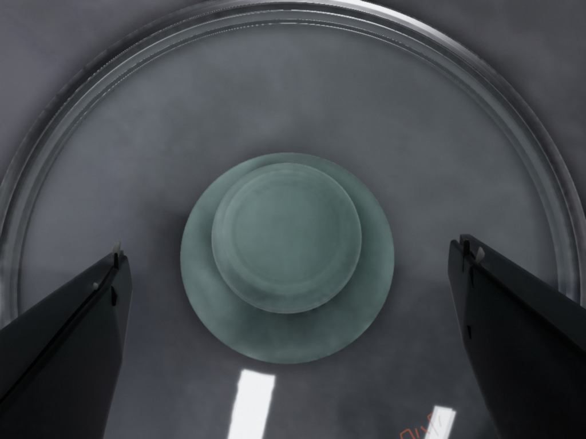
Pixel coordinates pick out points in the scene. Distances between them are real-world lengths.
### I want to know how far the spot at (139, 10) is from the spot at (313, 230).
around 10.7 cm

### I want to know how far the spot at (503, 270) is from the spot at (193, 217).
around 7.4 cm

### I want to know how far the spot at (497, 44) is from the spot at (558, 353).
around 12.8 cm

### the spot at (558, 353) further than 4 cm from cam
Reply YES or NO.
YES

